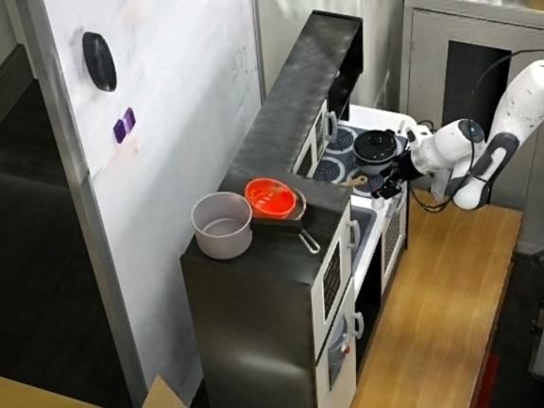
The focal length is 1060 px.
the dark lid near (381, 149) physical width: 0.12m.
farther one between the pot near (223, 210) and the dark lid near (381, 149): The dark lid.
the microwave door near (307, 162) camera range: 2.57m.
lens-to-door near (324, 283) distance: 2.32m.
